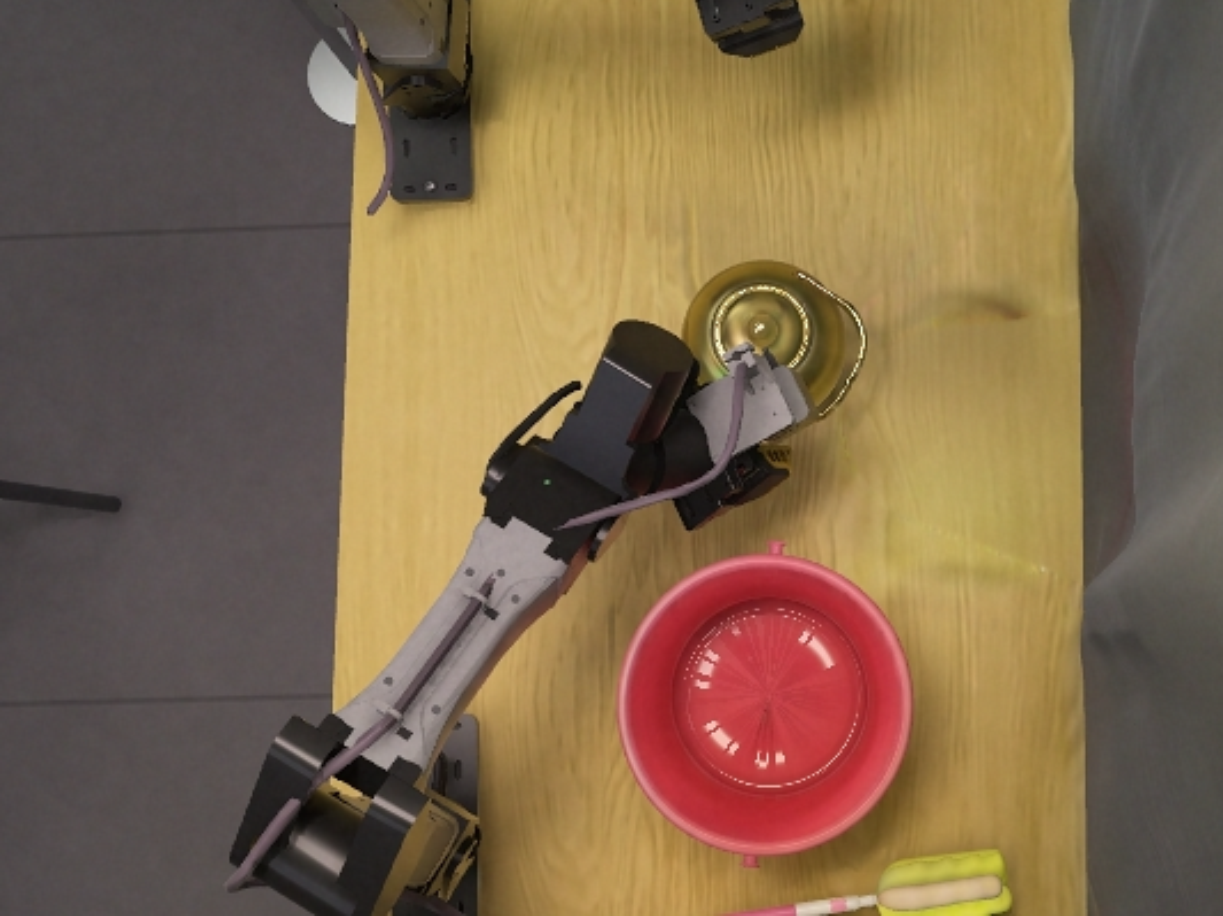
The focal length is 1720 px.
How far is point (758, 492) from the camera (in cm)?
125.1
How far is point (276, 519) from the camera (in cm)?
218.0
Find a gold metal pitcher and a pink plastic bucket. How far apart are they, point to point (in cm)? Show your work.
Gold metal pitcher: at (829, 361), depth ≈ 133.8 cm
Pink plastic bucket: at (783, 671), depth ≈ 138.5 cm
Gap in the image plane ≈ 24.9 cm
Depth gap = 138.5 - 133.8 = 4.7 cm
Total distance = sqrt(gap in the image plane^2 + depth gap^2) = sqrt(24.9^2 + 4.7^2) = 25.3 cm
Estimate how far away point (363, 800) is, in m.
1.100
